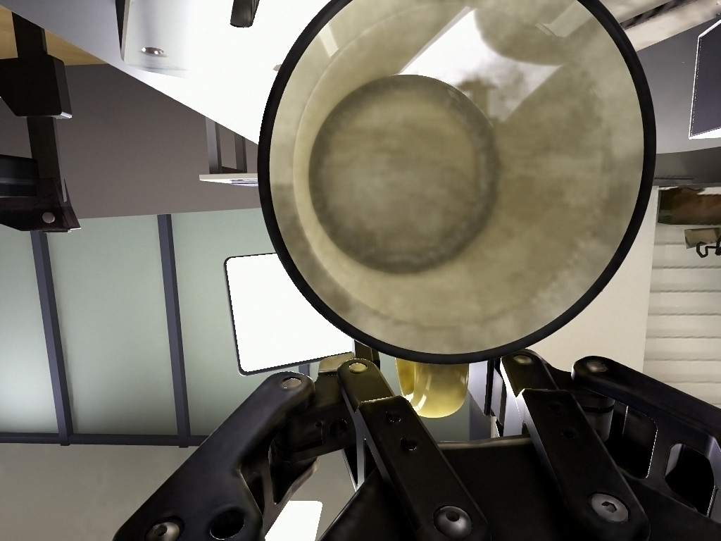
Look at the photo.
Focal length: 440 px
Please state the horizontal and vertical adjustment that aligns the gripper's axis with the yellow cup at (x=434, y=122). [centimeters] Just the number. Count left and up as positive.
(-1.2, +8.1)
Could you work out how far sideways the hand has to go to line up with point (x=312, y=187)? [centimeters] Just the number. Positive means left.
+3.7
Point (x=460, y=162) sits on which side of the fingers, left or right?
right
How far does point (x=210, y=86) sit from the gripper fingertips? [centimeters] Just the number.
14.1
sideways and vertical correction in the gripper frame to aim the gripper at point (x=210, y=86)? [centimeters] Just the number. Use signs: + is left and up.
(+8.2, +9.7)
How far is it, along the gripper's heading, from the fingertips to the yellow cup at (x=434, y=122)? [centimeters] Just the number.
2.9
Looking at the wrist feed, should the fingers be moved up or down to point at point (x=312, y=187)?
up
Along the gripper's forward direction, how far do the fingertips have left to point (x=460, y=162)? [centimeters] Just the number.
2.8
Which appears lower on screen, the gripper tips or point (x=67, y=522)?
point (x=67, y=522)
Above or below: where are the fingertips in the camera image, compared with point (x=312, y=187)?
below
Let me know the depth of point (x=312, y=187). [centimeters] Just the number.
17.4
